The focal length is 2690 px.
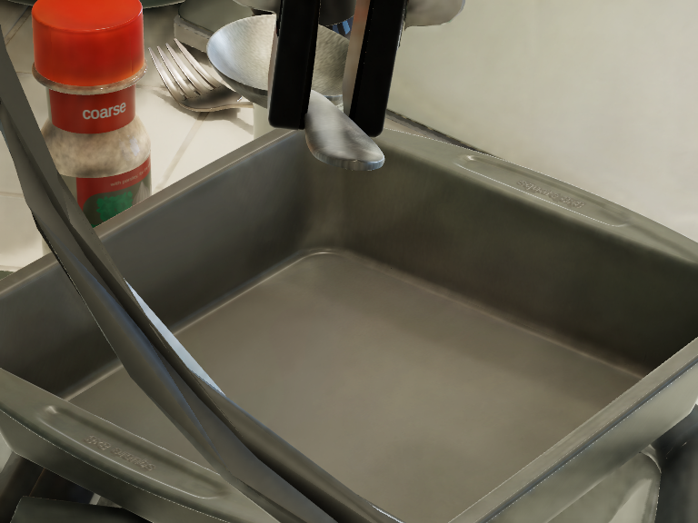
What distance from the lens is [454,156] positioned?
3.356 ft

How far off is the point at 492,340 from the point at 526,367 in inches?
0.86

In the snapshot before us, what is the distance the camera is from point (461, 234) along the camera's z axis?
1016 mm

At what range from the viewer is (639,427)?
91.5 cm

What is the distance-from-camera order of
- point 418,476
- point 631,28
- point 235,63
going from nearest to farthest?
point 235,63 < point 418,476 < point 631,28

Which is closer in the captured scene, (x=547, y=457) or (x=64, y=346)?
(x=547, y=457)

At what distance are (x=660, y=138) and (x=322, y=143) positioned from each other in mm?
644

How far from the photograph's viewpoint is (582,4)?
3.970 ft

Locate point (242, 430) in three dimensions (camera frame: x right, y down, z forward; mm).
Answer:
(-12, 19, 296)

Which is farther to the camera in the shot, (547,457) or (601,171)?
(601,171)

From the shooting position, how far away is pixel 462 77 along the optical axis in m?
1.184

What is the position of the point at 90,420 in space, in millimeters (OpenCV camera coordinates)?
(-84, 52, 870)

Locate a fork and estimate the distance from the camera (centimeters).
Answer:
(204,103), 121.3 centimeters

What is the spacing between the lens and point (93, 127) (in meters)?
1.039

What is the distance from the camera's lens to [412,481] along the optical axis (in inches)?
36.14

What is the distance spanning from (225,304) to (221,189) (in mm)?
44

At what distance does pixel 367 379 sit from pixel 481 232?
0.254 ft

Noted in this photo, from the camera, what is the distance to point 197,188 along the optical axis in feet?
3.295
